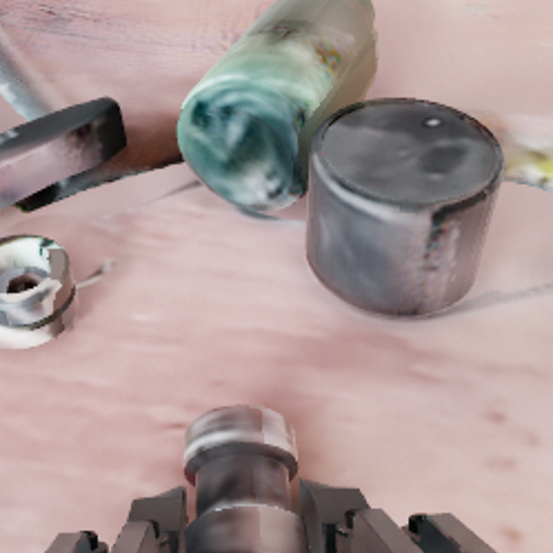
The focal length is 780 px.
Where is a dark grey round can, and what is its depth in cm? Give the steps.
Position in the image: (389, 285)
Edges: (304, 243), (479, 266)
Apparent span = √((479 - 304)² + (266 - 243)²) = 177 px
Actual span ≈ 6.3 cm
Depth = focal length · actual span / apparent span = 780 · 6.3 / 177 = 27.8 cm
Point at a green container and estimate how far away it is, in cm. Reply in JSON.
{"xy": [334, 41], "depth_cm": 31.7}
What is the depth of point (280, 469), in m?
0.212
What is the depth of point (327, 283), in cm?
28.7
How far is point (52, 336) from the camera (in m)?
0.277
